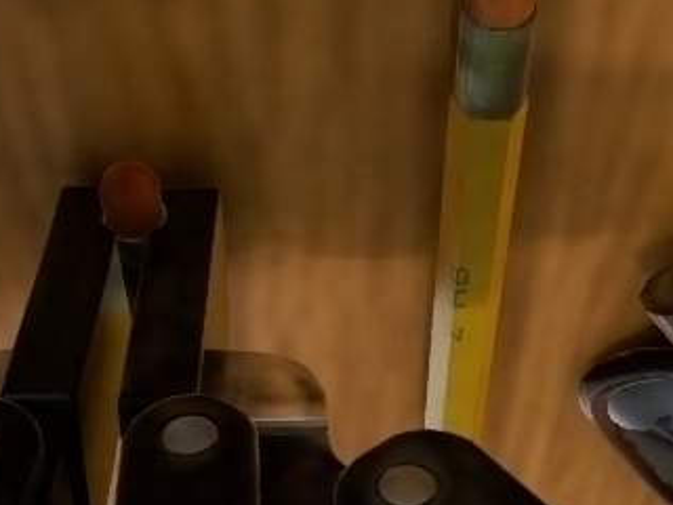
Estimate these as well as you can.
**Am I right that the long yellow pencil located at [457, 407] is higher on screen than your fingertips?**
No.

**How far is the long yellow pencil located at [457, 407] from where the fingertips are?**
I'd put it at 47 millimeters.

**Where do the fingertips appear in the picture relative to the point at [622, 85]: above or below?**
The fingertips appear below the point at [622, 85] in the picture.

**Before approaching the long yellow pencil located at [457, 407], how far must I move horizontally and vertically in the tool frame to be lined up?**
Go 37 millimeters right and 28 millimeters down.

